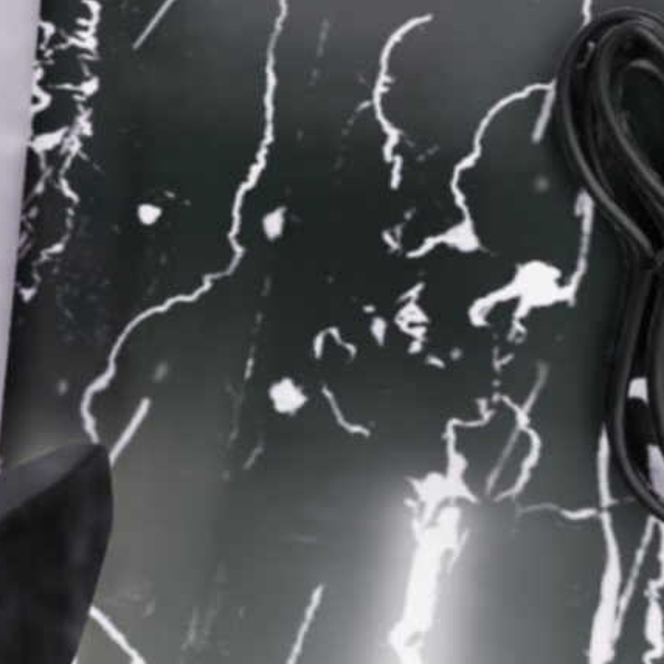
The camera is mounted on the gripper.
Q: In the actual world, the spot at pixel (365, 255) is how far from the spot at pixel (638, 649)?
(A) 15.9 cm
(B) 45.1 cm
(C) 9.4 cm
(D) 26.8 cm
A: (C) 9.4 cm
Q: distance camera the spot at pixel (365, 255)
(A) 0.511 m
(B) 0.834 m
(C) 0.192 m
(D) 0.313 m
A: (C) 0.192 m
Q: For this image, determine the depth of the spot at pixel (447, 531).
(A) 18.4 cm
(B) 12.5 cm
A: (A) 18.4 cm
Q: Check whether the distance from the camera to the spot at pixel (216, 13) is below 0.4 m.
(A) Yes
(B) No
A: (A) Yes
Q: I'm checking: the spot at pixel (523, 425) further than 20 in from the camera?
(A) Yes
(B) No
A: (B) No
